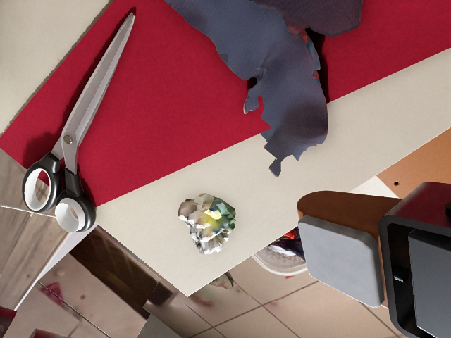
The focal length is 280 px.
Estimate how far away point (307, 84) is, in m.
0.171
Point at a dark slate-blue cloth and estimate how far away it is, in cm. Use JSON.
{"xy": [276, 59], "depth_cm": 17.1}
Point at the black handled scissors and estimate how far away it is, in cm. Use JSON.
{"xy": [69, 141], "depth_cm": 25.5}
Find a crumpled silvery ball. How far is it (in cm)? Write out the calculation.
Location: (211, 227)
Opposite edges: (196, 196), (224, 242)
Size in the image = √((224 - 196)² + (242 - 196)²) = 54 px
Physical size ≈ 4.7 cm
Depth = focal length · physical size / size in the image = 280 · 4.7 / 54 = 24.4 cm
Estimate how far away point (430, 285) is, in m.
0.062
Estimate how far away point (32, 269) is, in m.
0.546
